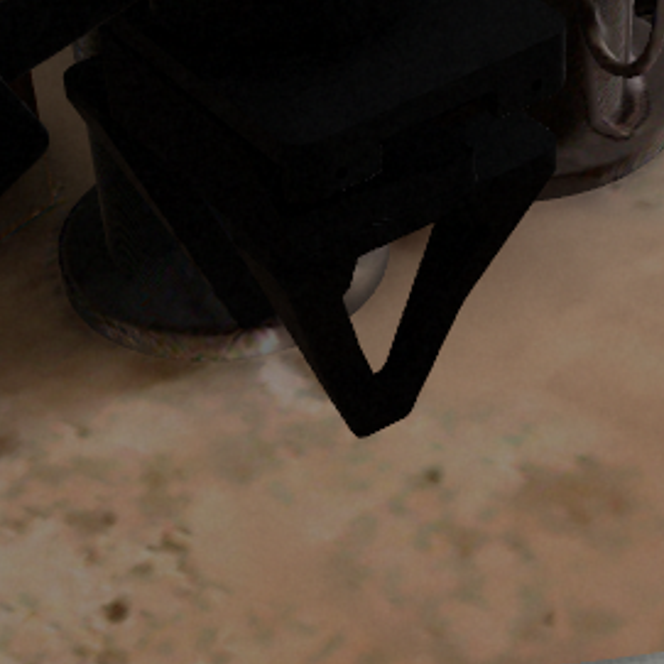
Q: Let me know how far beyond the spot at (209, 121) the spot at (165, 314) sits along the viewing direction. Measure in mm.
A: 434 millimetres.
Q: From where this photo was taken, how far away is the spot at (324, 236)? Measure in mm.
A: 391 millimetres.
Q: Let me know the depth of the spot at (554, 106). Measure in mm.
A: 899 millimetres.
Q: What distance separates the spot at (123, 184) from the camera? Measure in mm.
A: 821 millimetres.
Q: How far from the camera would you say the spot at (204, 11) is? Measure in mm.
A: 392 millimetres.
Q: how far between the spot at (554, 106) and the spot at (324, 236)
Measure in mm.
A: 523 millimetres.
Q: What's the straight distance from the spot at (209, 121) over to the spot at (204, 11)? Measure in mm.
A: 22 millimetres.
